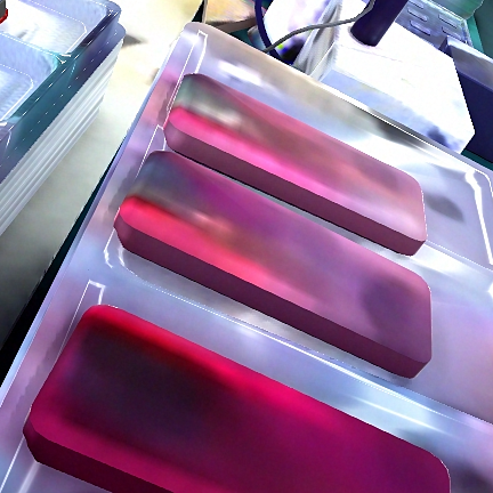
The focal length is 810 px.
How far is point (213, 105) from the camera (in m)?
0.329
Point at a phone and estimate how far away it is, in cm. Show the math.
Pixel: (235, 244)
Edge pixels: (129, 190), (432, 342)
Span in pixels = sqrt((432 - 129)**2 + (342 - 190)**2) = 339 px
Real span ~ 11.5 cm
Distance = focal length * real span / span in pixels = 810 * 11.5 / 339 = 27.5 cm
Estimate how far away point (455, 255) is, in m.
0.358
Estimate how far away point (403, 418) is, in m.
0.268
